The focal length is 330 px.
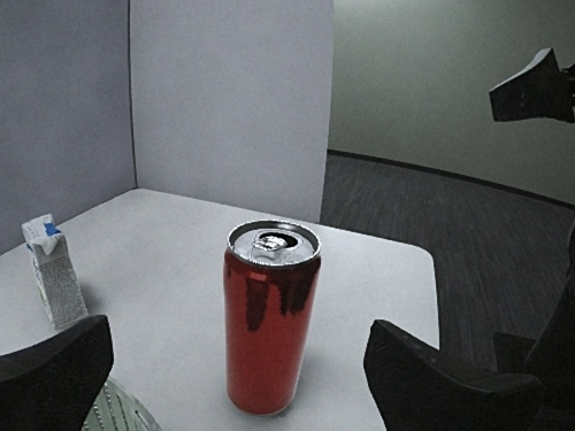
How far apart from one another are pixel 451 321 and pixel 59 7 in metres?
1.800

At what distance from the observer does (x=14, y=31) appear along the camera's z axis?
1.010 feet

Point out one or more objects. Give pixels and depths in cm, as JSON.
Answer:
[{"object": "red drink can", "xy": [253, 270], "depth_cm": 16.9}]

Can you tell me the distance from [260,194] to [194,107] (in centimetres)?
19.7

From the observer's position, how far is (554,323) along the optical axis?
0.196 m

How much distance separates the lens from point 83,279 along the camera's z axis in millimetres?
354

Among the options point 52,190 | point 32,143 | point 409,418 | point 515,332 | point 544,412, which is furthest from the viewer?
point 515,332

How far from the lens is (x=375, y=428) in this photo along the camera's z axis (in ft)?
0.733

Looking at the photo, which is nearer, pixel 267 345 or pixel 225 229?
pixel 267 345

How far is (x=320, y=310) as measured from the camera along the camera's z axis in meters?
0.357

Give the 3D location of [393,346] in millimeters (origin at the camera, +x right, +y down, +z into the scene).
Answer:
(37, 43, 102)

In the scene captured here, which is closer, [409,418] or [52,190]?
[409,418]

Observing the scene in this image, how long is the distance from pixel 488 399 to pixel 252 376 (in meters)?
0.173

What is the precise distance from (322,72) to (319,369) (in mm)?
406

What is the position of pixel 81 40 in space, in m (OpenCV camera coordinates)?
(-0.341, -0.309, 0.433)

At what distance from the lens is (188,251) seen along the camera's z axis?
447 mm

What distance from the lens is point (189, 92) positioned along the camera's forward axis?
1.791 ft

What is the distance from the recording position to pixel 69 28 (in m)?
0.401
